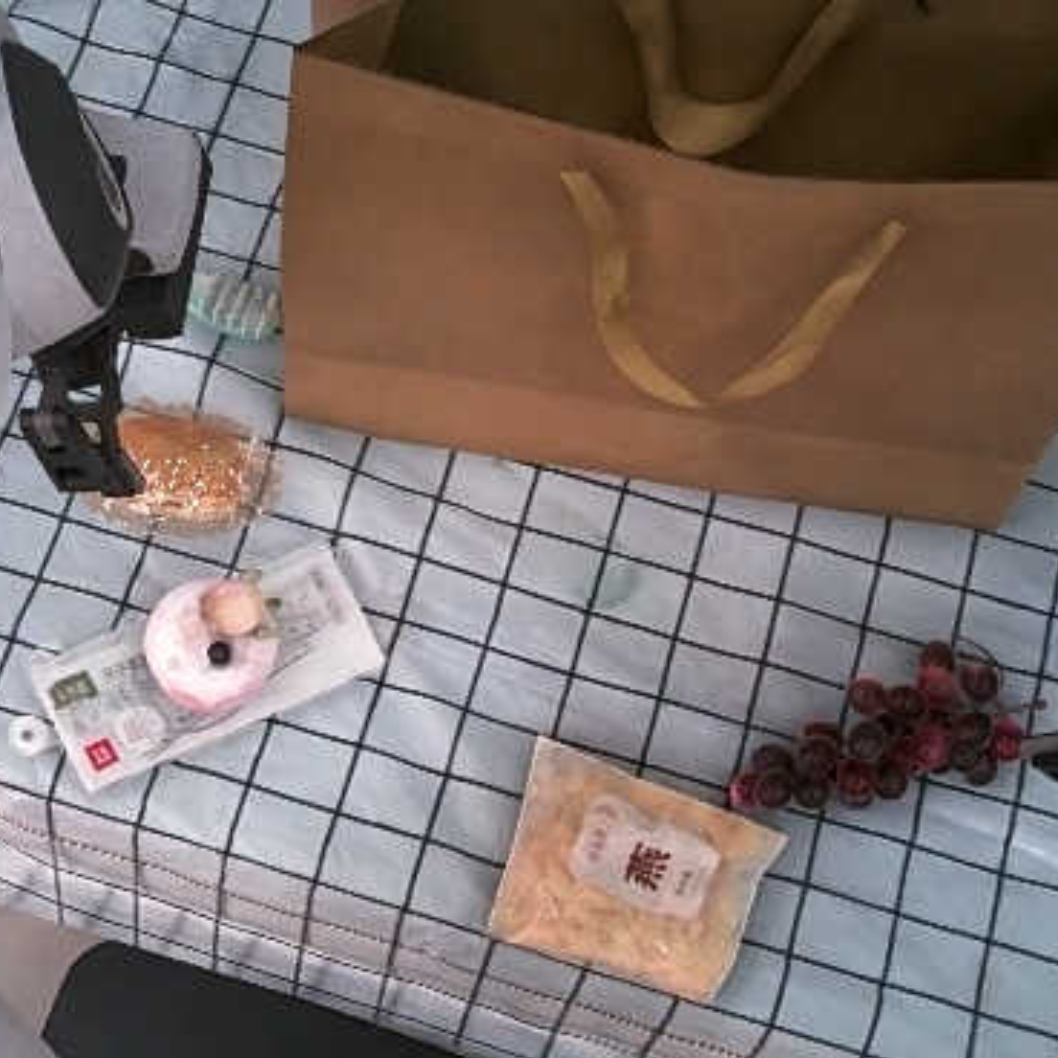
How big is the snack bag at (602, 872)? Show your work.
True span ≈ 12.3 cm
Endpoints: (514, 836), (743, 930)
Span in the image = √((743 − 514)² + (930 − 836)²) = 248 px
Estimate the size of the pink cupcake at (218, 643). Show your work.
True span ≈ 7.0 cm
Endpoints: (205, 577), (231, 709)
Span in the image = √((231 − 205)² + (709 − 577)²) = 135 px
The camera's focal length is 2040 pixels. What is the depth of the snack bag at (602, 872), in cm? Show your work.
Distance = focal length × true span ÷ span in the image = 2040 × 12.3 ÷ 248 = 101.2 cm
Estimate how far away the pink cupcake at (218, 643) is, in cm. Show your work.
Distance = focal length × true span ÷ span in the image = 2040 × 7.0 ÷ 135 = 105.8 cm
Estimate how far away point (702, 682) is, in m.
1.09
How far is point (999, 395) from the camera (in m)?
1.03
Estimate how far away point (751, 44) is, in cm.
100.0
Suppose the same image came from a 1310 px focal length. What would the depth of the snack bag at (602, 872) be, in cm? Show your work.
Distance = focal length × true span ÷ span in the image = 1310 × 12.3 ÷ 248 = 65.0 cm
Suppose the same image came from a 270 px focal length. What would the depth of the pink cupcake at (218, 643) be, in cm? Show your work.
Distance = focal length × true span ÷ span in the image = 270 × 7.0 ÷ 135 = 14.0 cm
